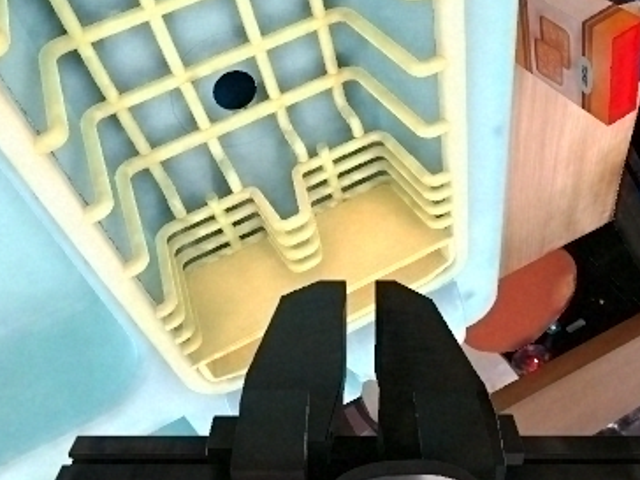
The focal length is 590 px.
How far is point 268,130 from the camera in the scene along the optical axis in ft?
0.800

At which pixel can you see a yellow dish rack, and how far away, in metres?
[389,224], 0.248 metres

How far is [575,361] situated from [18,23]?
13.89 inches

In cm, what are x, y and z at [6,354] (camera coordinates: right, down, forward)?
(-13.2, 4.8, 25.6)

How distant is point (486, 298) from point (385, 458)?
0.704ft

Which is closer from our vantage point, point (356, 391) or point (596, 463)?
point (596, 463)

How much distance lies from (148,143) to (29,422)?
11.7 cm

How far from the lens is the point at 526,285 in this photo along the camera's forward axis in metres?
1.094

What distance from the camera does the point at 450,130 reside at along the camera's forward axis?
7.86 inches

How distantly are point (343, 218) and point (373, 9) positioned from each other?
85mm

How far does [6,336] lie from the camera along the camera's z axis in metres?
0.260

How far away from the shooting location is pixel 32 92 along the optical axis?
0.163 meters

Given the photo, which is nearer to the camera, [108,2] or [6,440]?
[108,2]

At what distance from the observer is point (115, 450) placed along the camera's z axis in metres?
0.102

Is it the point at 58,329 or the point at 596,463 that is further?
the point at 58,329

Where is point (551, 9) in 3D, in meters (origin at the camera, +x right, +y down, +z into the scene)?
(0.101, -0.100, 0.254)

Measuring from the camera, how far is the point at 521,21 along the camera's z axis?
0.282 meters

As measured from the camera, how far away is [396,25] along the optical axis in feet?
0.669
